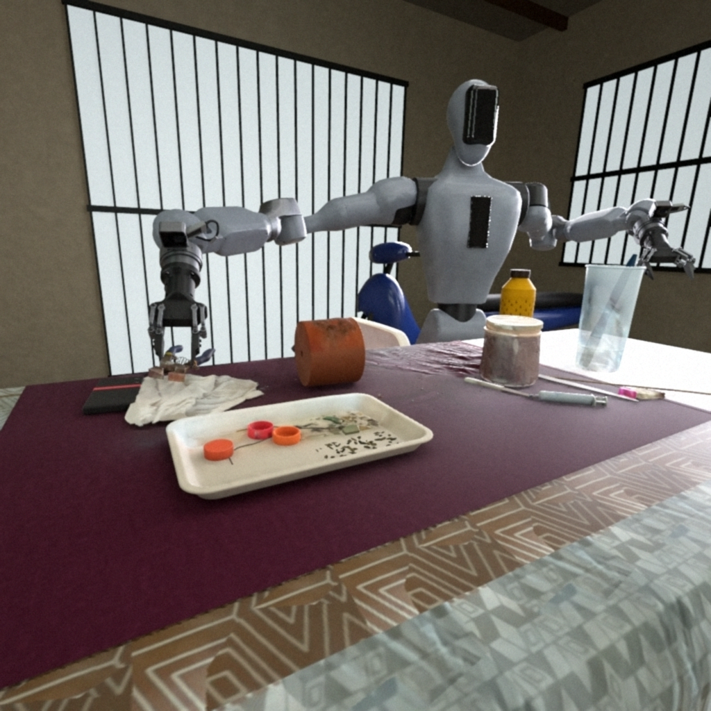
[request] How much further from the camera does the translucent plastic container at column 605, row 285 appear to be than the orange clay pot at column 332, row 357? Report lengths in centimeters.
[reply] 14.7
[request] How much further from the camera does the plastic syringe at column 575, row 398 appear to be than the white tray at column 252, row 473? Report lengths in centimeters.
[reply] 23.5
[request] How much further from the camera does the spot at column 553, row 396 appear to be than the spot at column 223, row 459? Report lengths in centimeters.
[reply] 21.6
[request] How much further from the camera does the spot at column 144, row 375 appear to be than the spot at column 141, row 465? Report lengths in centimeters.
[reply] 31.9
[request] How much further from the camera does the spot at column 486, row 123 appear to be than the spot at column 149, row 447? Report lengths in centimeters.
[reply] 64.8
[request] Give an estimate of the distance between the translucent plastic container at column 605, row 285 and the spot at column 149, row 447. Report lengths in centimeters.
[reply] 85.8
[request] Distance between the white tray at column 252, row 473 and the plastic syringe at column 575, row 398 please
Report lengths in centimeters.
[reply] 52.3
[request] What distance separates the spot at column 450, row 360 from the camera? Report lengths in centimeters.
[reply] 95.7
